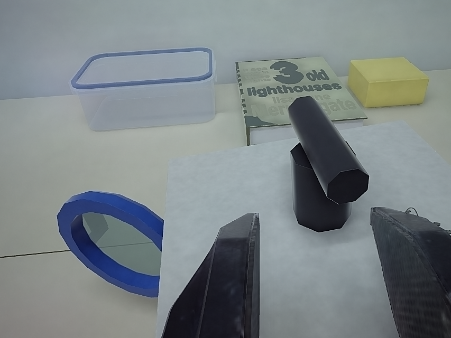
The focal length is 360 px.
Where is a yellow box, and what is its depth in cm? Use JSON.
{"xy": [403, 83], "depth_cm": 55.8}
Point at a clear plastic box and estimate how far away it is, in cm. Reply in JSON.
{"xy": [200, 97], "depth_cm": 52.7}
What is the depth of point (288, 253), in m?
0.133
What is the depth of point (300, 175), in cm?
12.9
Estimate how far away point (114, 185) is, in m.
0.435
